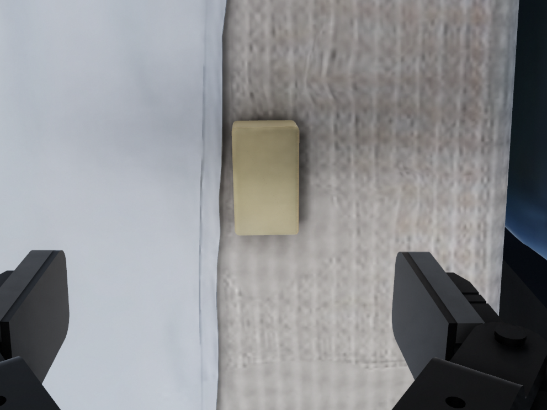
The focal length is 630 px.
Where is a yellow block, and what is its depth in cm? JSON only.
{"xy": [260, 185], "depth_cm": 23.5}
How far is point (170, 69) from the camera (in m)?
0.23
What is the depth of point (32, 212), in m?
0.25
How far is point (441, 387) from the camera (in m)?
0.08
